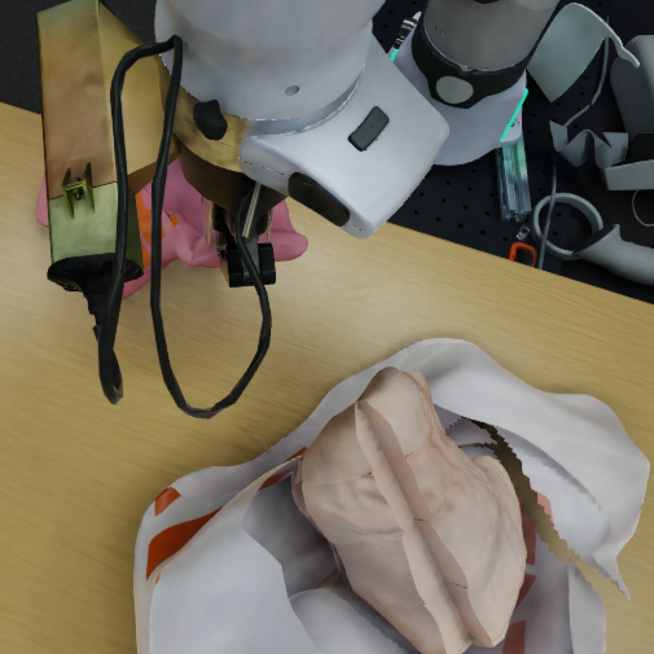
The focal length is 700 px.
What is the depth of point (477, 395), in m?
0.537
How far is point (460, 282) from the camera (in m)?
0.625
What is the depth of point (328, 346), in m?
0.599
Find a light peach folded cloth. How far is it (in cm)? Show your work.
Pixel: (390, 521)
Edges: (331, 418), (508, 622)
Apparent size = √((508 − 331)² + (622 − 418)²) = 270 px
Actual size ≈ 16.5 cm
Depth = focal length × actual size / apparent size = 700 × 16.5 / 270 = 42.8 cm
